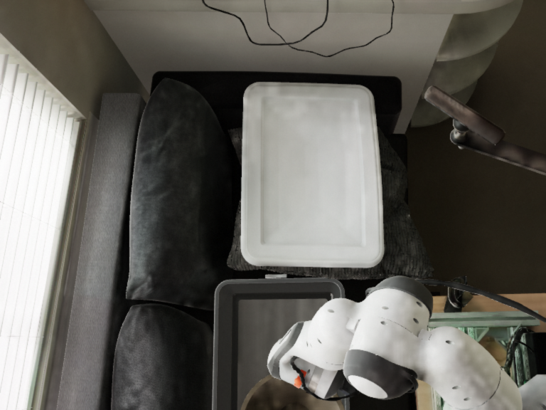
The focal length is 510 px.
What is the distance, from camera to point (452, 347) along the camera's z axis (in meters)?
0.81

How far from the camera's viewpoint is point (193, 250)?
1498mm

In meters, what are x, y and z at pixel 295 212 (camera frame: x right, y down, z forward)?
(0.066, 0.022, 1.511)

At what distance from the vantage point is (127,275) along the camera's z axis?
151.7cm

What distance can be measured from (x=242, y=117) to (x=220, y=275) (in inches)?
21.57

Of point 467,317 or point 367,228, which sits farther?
point 367,228

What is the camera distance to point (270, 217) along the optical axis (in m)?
1.50

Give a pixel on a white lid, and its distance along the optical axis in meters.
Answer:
(315,201), 1.527 meters

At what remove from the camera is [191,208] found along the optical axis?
4.901 feet

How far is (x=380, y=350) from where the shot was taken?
0.83 m

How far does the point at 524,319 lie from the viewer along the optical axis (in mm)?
1333

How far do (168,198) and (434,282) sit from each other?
808 mm

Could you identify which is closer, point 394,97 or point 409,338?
point 409,338

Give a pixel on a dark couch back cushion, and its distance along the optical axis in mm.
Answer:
[179, 223], 1449 mm

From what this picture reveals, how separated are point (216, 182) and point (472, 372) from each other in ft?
3.33

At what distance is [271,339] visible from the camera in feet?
5.52

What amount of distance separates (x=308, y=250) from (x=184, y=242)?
1.161 feet

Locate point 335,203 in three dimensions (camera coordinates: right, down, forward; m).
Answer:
(0.184, -0.005, 1.525)

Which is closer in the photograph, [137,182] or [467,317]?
[467,317]
